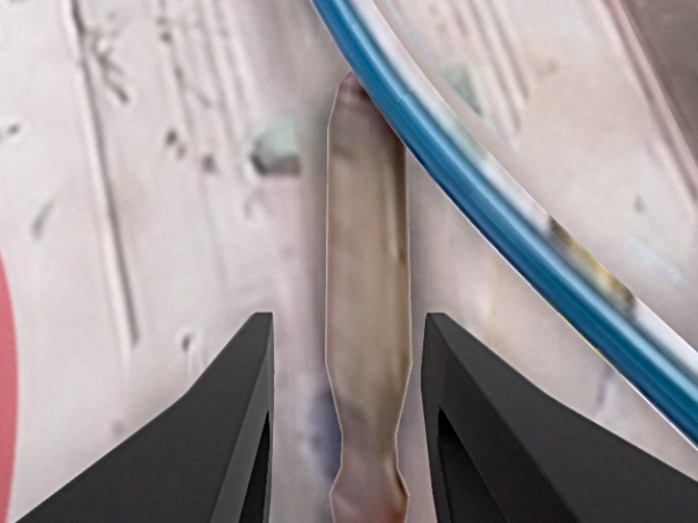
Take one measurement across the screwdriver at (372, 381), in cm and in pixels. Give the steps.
Physical span ≈ 1.3 cm
Opposite edges: (329, 381), (408, 381)
Span in the image = 408 - 329 = 79 px
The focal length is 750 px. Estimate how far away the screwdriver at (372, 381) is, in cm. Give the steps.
Distance from the camera = focal length × physical span / span in the image = 750 × 1.3 / 79 = 12.3 cm
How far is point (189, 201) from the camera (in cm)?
14.7
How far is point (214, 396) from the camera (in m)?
0.080
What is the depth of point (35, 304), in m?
0.141
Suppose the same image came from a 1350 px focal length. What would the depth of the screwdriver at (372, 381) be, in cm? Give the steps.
Distance from the camera = focal length × physical span / span in the image = 1350 × 1.3 / 79 = 22.2 cm
